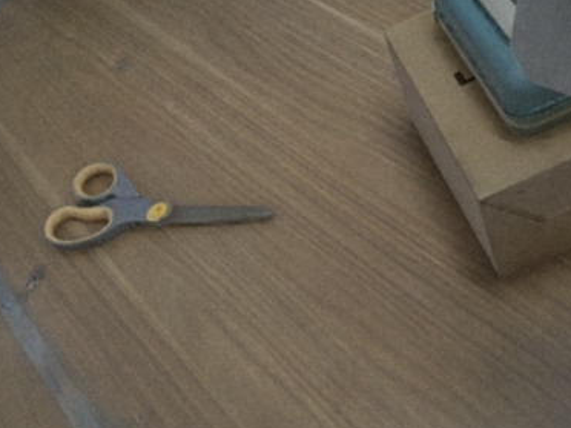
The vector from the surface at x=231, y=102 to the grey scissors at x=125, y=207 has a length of 5 in.
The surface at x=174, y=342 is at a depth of 20 in.
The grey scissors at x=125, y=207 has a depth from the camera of 23 in.
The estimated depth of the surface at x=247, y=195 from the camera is 22 in.
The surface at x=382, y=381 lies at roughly 17 in from the camera.
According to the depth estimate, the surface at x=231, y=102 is 25 in from the camera.
